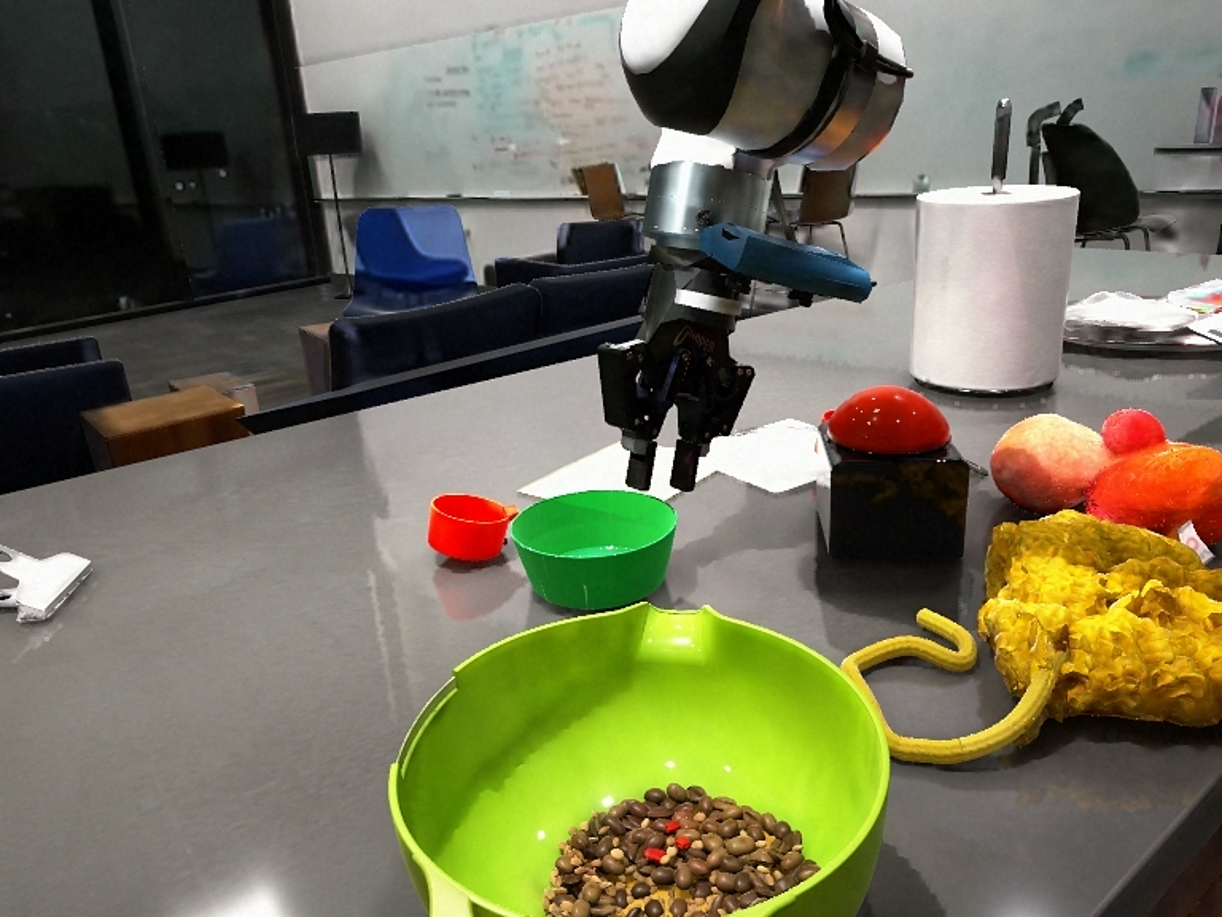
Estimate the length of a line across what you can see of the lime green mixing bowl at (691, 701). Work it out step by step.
Physical size ≈ 19.0 cm
Edges: (397, 759), (889, 759)
Apparent size = 889 - 397 = 492 px
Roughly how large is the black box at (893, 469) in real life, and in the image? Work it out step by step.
Physical size ≈ 12.8 cm
Edges: (893, 385), (893, 558)
Apparent size = 558 - 385 = 173 px
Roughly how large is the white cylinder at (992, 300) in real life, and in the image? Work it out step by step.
Physical size ≈ 21.1 cm
Edges: (988, 391), (998, 195)
Apparent size = sqrt((998 - 988)^2 + (391 - 195)^2) = 196 px
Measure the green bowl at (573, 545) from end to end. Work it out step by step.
Physical size ≈ 10.6 cm
Edges: (517, 550), (671, 550)
Apparent size = 671 - 517 = 154 px
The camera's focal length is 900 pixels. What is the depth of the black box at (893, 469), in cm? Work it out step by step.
Depth = focal length * physical size / apparent size = 900 * 12.8 / 173 = 66.6 cm
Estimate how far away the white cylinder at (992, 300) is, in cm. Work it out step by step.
Depth = focal length * physical size / apparent size = 900 * 21.1 / 196 = 96.9 cm
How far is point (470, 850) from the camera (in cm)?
37.7
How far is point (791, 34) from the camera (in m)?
0.49
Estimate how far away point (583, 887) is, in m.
0.38
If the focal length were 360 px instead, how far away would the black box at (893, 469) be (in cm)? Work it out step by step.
Depth = focal length * physical size / apparent size = 360 * 12.8 / 173 = 26.6 cm
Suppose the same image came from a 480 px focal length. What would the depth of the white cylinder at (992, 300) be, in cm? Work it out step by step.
Depth = focal length * physical size / apparent size = 480 * 21.1 / 196 = 51.7 cm
